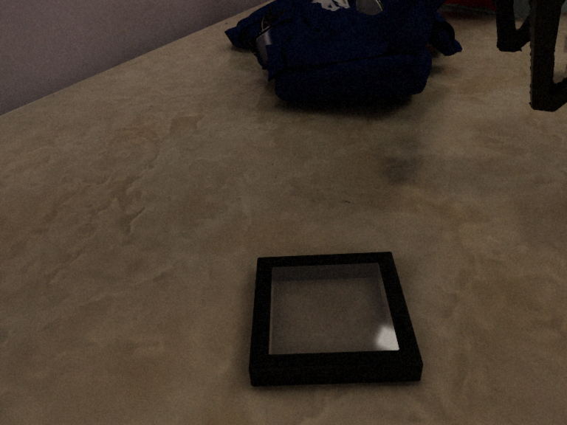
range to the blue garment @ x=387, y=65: 14.4 inches
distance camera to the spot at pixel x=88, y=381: 7.9 inches
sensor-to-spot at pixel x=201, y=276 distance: 9.9 inches
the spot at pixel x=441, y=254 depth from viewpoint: 9.9 inches
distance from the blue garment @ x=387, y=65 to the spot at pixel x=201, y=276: 9.0 inches
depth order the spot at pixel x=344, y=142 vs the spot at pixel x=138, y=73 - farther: the spot at pixel x=138, y=73
